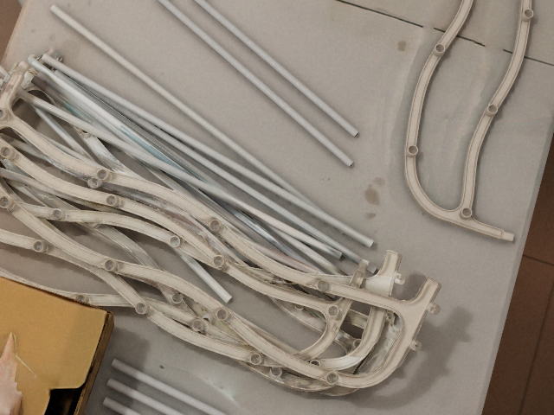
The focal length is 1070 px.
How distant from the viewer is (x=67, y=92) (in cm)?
139.1

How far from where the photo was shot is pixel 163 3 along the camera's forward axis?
1452mm

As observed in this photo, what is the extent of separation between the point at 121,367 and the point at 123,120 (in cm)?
32.1

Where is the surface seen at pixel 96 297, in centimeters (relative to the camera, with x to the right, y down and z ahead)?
(-22.1, 11.1, 130.6)

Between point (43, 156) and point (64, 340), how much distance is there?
0.262 m

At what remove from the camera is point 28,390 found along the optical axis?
3.870 ft

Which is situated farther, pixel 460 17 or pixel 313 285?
pixel 460 17

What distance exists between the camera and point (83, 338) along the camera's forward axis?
119.6 cm

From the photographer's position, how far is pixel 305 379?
1.297 metres

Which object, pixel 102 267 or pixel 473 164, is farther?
pixel 473 164

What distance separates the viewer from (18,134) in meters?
1.338

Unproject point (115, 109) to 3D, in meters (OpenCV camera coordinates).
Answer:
(-0.214, -0.130, 1.413)

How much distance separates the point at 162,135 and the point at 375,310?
37.0 cm

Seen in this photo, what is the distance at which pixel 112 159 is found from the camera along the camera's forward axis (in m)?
1.375

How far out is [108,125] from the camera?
138.6cm

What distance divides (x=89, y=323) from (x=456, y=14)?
2.174 ft

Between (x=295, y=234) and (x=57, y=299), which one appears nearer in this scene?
(x=57, y=299)
